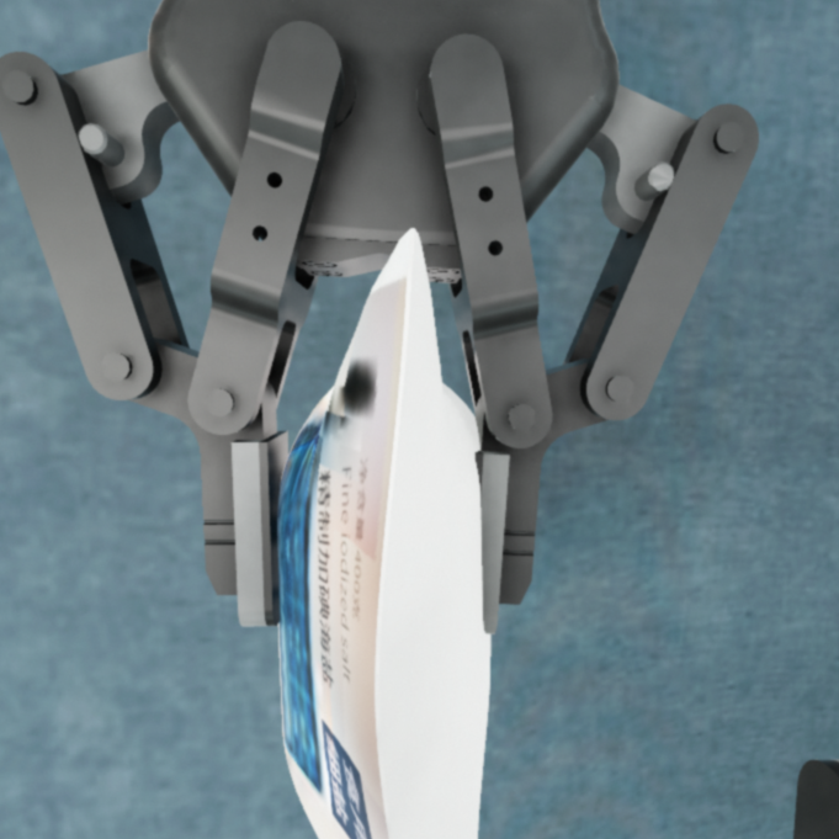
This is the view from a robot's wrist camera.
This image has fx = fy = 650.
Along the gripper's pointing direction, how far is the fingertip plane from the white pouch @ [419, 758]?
0.016 m
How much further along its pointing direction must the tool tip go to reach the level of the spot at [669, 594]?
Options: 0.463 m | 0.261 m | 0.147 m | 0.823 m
0.261 m
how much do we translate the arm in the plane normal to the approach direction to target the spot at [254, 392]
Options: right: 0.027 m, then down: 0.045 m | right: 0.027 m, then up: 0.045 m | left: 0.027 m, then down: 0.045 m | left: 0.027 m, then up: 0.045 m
left: 0.027 m, then up: 0.045 m
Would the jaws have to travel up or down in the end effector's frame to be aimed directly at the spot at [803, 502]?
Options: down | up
down
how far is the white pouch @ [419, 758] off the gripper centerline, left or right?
right: 0.003 m
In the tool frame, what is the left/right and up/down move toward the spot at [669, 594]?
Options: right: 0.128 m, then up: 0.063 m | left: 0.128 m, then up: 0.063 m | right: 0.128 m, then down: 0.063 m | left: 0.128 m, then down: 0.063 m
right: 0.128 m, then down: 0.063 m
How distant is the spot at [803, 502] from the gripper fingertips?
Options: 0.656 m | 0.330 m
0.330 m
